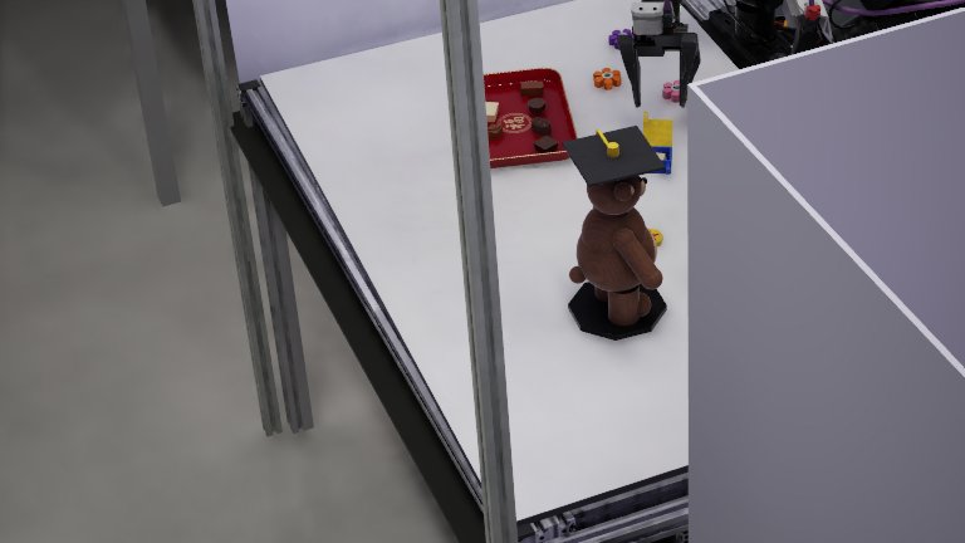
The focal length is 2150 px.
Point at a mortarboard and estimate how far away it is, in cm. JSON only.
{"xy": [632, 155], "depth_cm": 275.9}
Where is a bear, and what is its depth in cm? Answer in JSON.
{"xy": [605, 311], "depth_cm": 290.2}
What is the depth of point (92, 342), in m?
4.16
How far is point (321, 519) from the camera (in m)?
3.72
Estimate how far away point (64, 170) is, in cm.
463.9
